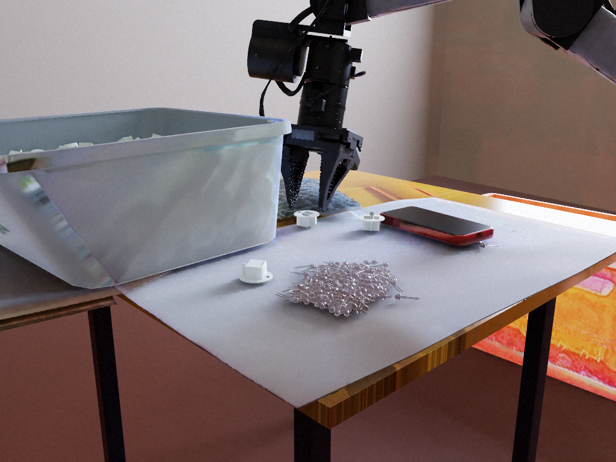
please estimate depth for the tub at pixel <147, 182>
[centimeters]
56.9 centimeters

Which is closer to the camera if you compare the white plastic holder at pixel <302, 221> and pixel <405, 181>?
The white plastic holder at pixel <302, 221>

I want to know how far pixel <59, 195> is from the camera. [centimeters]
51.5 centimeters

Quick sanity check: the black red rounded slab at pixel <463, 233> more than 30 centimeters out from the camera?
Yes

